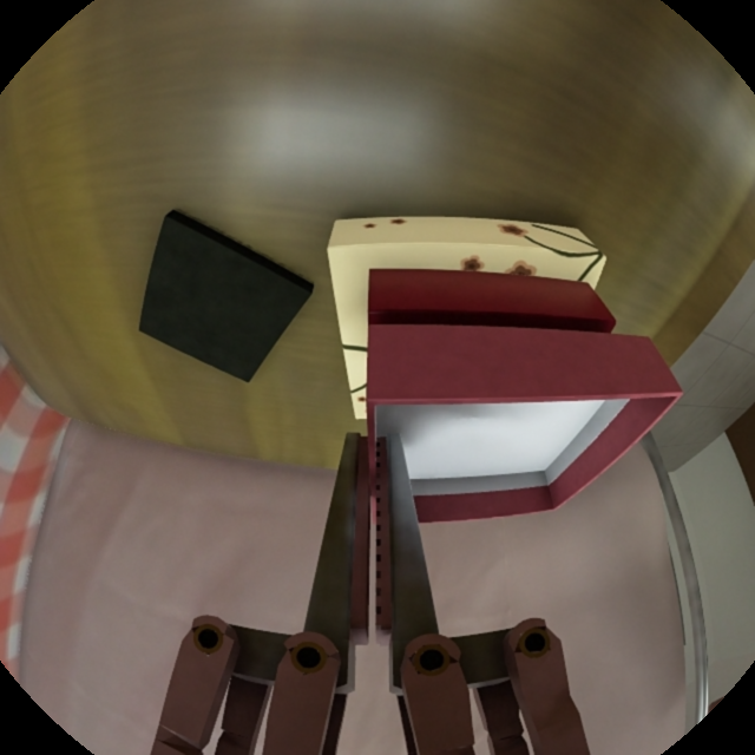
Operator: Looking at the image, is the black insert card at (x=241, y=319) situated on the gripper's left or right?
Robot: Left
Operator: up or down, tool frame, gripper line to the black insert card at (x=241, y=319), how far
Robot: Up by 21 mm
Operator: How far must the jaws travel forward to reach the level of the black insert card at (x=241, y=319)?
Robot: Approximately 72 mm
